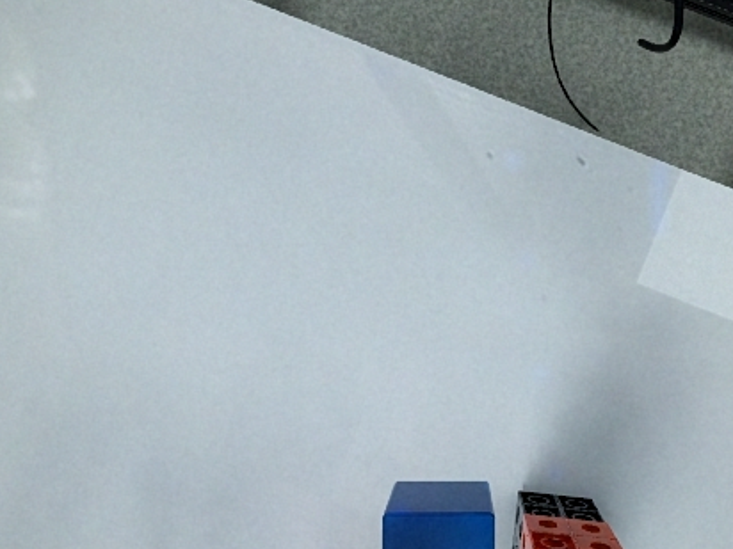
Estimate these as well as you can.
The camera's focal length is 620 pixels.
From the viewpoint of this photo, the point at (x=534, y=533) is 0.255 meters away.
Relative to the camera, the point at (x=568, y=196) sits at a depth of 0.311 meters.
The point at (x=378, y=109) and the point at (x=568, y=196) are 0.108 meters apart.
The camera's distance to the point at (x=378, y=109) comes out to 0.327 meters.
The point at (x=182, y=132) lies at a distance from the point at (x=98, y=176) of about 0.049 meters.
The camera is separated from the point at (x=98, y=176) by 0.350 meters.
